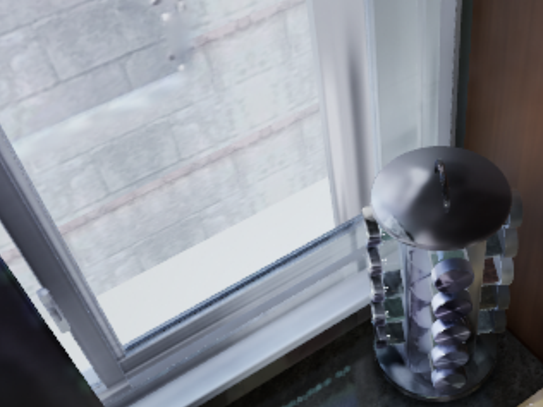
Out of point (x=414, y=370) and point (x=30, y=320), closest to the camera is point (x=30, y=320).
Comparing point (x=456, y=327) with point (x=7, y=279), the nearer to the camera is point (x=7, y=279).
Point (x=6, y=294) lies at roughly 677 mm from the camera.
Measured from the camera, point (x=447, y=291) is 848 mm away.
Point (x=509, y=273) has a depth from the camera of 954 mm.
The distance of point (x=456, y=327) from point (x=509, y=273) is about 115 mm.
